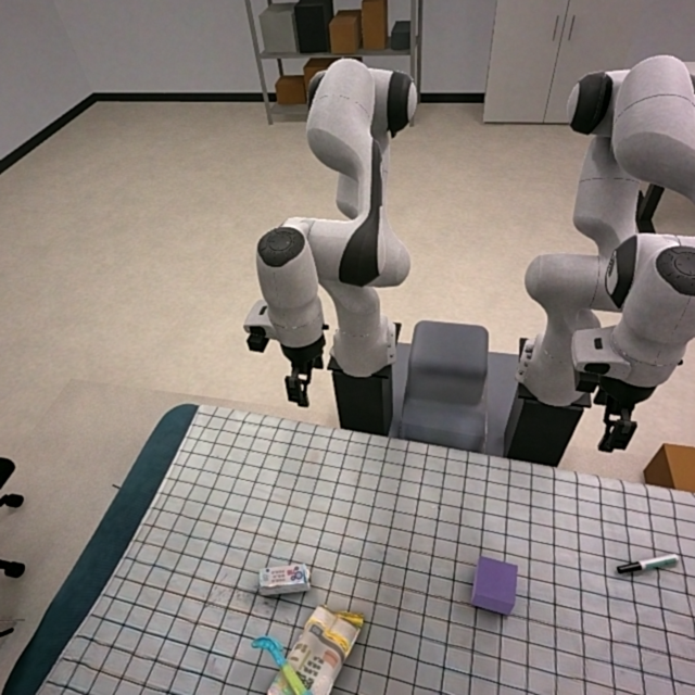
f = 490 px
Point (x=425, y=545) has a depth from the camera of 100.6 centimeters.
The purple cube seen at (x=497, y=586) has a depth from the camera of 88.1 centimeters.
Point (x=134, y=553) has a depth from the camera of 104.3 centimeters.
Point (x=249, y=633) has a depth from the camera of 92.3 centimeters.
Point (x=311, y=480) has a depth from the camera of 112.5 centimeters.
Point (x=286, y=456) has a depth from the camera of 117.2 centimeters.
